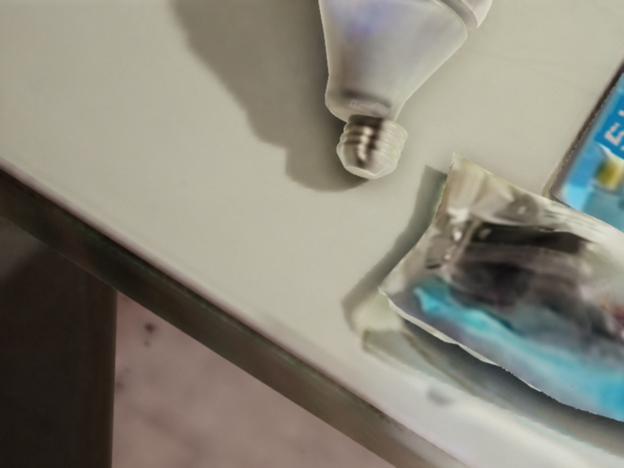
If I'm looking through this camera, how far away is point (x=337, y=44)? No need to be exact.
Answer:
0.68m.
Given point (x=78, y=429) and point (x=510, y=211), return the one closer to the camera.
Answer:
Point (x=510, y=211).
camera to point (x=526, y=358) distance pls
No need to be exact.
Answer:
0.66m.
What depth does the camera see point (x=331, y=7) at? No need to be exact.
Answer:
0.69m.
I'd like the distance from the camera to point (x=449, y=324). No need to be exact.
Answer:
0.66m.
Quick one: depth of point (x=599, y=134)? No need to be exact.
Answer:
0.74m.
